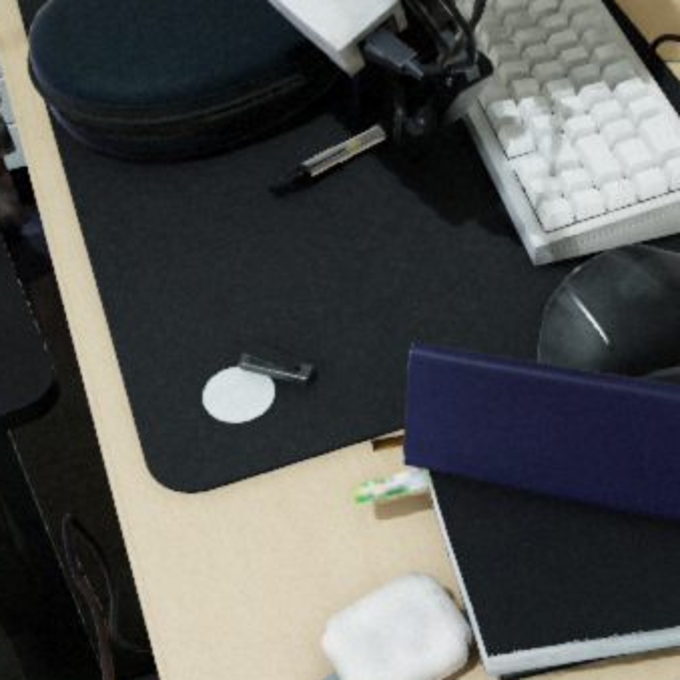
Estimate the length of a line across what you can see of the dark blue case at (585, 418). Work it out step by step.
True size: about 6.3 cm
Edges: (571, 501), (593, 371)
Apparent size = sqrt((593 - 571)^2 + (501 - 371)^2) = 132 px
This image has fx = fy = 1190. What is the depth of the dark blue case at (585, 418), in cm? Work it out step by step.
Depth = focal length * true size / apparent size = 1190 * 6.3 / 132 = 56.8 cm
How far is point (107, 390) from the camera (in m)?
0.638
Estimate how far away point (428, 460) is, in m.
0.560
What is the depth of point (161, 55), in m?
0.710
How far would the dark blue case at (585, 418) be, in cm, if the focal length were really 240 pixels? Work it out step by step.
Depth = focal length * true size / apparent size = 240 * 6.3 / 132 = 11.5 cm
